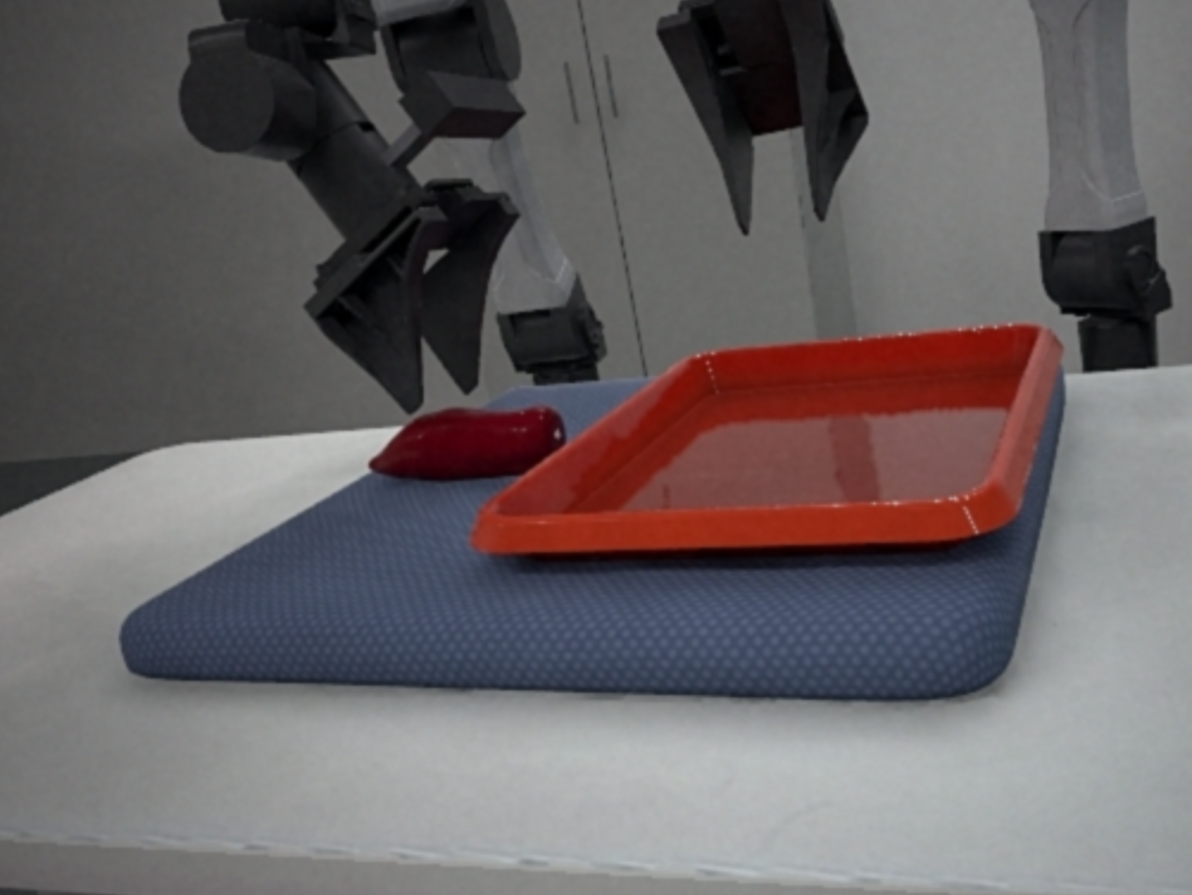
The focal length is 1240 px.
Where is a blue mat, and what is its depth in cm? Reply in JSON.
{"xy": [898, 624], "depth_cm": 48.1}
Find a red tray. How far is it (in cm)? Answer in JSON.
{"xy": [800, 470], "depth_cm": 67.1}
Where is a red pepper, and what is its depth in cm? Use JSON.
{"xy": [510, 446], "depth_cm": 74.4}
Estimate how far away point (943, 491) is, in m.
0.60
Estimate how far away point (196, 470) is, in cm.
106.4
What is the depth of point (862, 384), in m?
0.83
